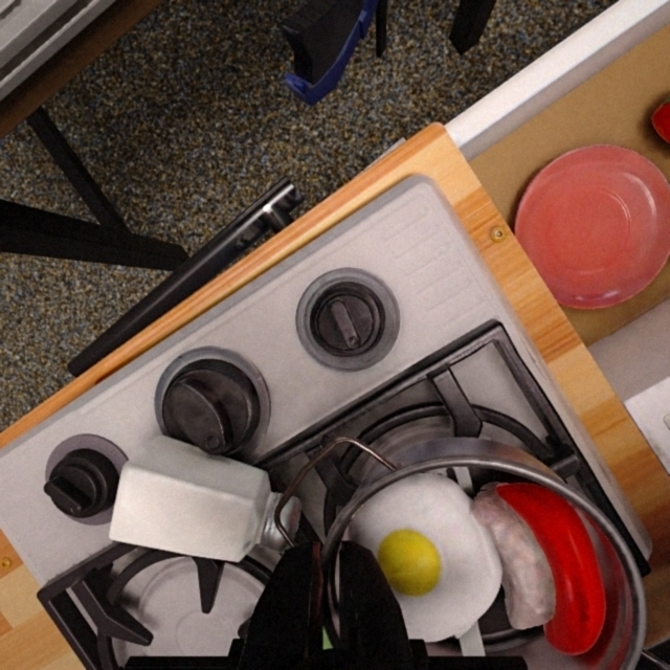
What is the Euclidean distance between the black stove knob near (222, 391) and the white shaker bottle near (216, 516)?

The distance is about 2 in.

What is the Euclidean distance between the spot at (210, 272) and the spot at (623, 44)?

11 in or so.

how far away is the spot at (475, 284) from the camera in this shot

8 in or so.

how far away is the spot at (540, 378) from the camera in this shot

The spot at (540, 378) sits about 8 in away.

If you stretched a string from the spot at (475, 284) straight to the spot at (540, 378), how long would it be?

It's about 2 in.

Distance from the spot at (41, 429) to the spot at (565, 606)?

Straight line: 10 in.

